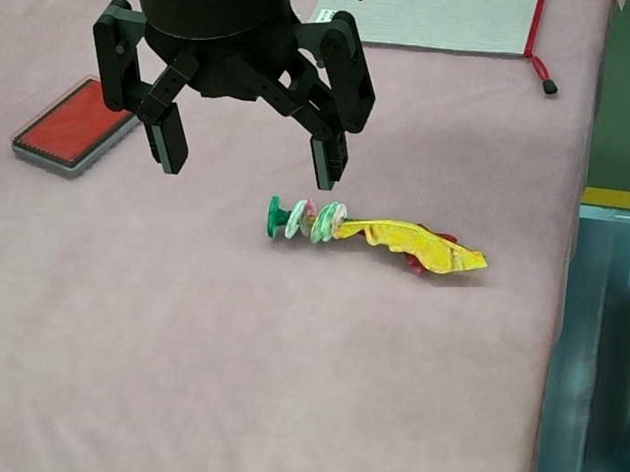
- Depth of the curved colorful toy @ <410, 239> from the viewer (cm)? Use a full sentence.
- The range from the camera to the curved colorful toy @ <410, 239> is 104 cm.
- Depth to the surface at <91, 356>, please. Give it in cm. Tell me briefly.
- The depth of the surface at <91, 356> is 101 cm.
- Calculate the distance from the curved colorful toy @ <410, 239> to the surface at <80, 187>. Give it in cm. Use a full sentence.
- Between the curved colorful toy @ <410, 239> and the surface at <80, 187>, the distance is 34 cm.
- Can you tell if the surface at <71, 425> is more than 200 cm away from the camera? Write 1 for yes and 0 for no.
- 0
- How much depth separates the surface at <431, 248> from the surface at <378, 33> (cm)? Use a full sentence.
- Along the optical axis, the surface at <378, 33> is offset behind the surface at <431, 248> by 27 cm.
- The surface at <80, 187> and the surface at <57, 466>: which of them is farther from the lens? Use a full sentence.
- Of the surface at <80, 187> and the surface at <57, 466>, the one farther from the camera is the surface at <80, 187>.
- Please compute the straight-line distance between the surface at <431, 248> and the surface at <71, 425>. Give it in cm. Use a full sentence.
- The surface at <71, 425> lies at a distance from the surface at <431, 248> of about 33 cm.
